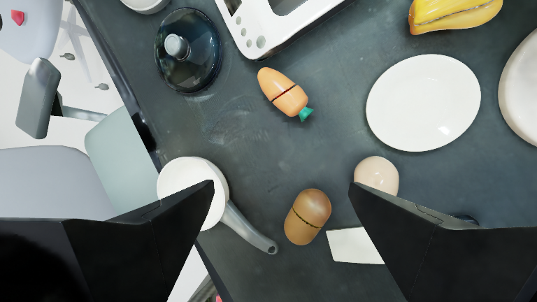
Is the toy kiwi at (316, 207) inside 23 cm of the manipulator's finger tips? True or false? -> True.
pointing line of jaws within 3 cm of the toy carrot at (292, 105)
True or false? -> False.
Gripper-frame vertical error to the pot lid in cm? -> up by 11.8
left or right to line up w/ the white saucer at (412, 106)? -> right
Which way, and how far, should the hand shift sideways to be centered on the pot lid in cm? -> left by 12.2
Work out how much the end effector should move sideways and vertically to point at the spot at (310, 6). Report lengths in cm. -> right by 3.3 and up by 14.4
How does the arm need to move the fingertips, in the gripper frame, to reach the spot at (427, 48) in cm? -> right by 15.8, up by 10.6 and forward by 10.4
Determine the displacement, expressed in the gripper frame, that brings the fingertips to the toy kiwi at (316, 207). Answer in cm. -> right by 4.5, down by 6.1 and forward by 6.5
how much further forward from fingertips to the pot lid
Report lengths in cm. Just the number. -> 16.3
